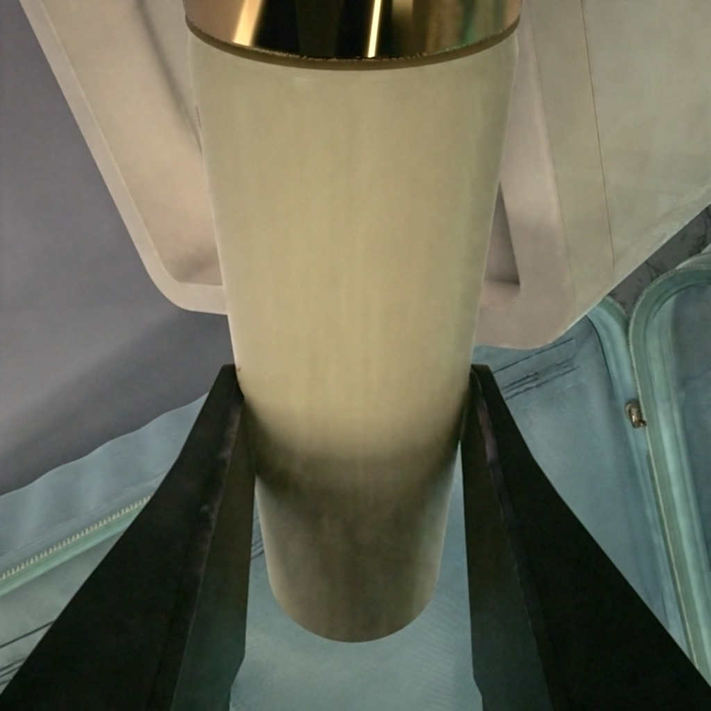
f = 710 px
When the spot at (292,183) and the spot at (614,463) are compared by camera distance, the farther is the spot at (614,463).
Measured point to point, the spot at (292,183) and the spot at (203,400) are 0.304 metres apart.
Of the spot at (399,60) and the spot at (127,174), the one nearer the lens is the spot at (399,60).
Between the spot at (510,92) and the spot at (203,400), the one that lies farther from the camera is the spot at (203,400).
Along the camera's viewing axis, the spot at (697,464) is 0.386 metres out.
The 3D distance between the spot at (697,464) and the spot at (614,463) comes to 0.043 metres.
